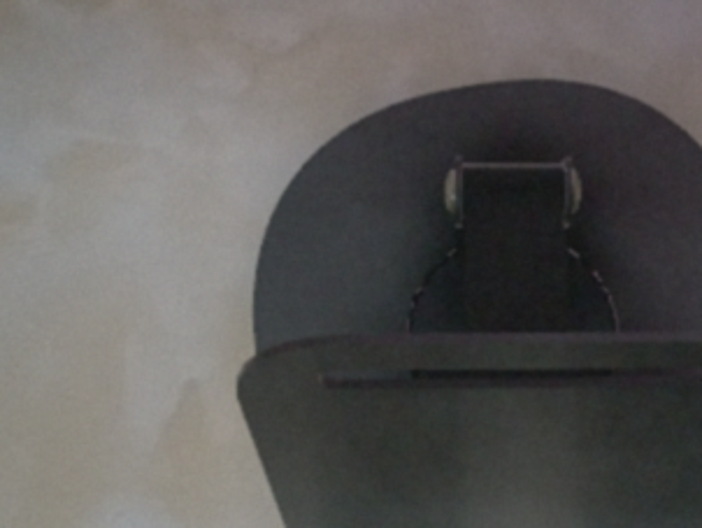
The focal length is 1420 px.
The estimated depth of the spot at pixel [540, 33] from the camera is 9.2 inches.
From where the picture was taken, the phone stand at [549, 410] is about 5.4 inches away.
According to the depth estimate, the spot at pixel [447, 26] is 9.3 inches from the camera.
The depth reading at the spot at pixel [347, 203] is 9.2 inches.
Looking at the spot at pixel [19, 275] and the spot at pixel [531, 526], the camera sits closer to the spot at pixel [531, 526].
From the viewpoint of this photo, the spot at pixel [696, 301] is 9.0 inches away.
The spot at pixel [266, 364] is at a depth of 5.1 inches.
